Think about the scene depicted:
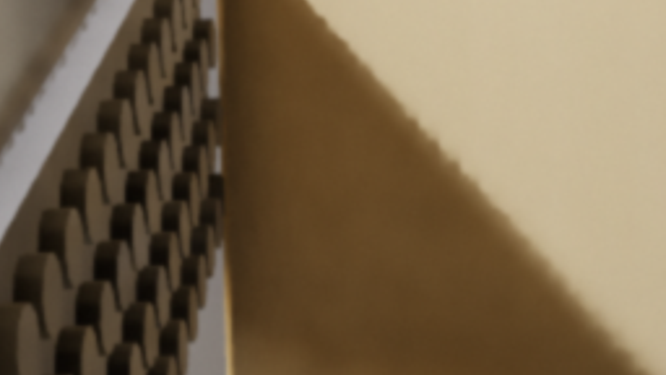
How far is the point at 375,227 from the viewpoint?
0.352ft

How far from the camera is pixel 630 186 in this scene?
0.348 feet

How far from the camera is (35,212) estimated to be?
6.5 centimetres

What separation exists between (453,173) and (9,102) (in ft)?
0.14

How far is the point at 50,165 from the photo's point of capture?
2.65 inches

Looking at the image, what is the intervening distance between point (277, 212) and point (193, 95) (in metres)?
0.01

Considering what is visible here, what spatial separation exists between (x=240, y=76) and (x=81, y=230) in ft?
0.14

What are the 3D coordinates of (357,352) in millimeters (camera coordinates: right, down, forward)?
(2, 10, 107)

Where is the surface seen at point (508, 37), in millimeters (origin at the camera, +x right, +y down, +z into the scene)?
(11, -10, 107)

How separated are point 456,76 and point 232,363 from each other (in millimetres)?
23

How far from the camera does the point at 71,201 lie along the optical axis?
0.224 ft

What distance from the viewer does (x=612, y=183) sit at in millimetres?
106

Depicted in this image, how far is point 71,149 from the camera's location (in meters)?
0.07

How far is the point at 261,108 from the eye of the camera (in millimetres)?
108

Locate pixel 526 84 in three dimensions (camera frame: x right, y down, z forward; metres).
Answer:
(0.012, -0.007, 0.107)

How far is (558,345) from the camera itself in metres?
0.11
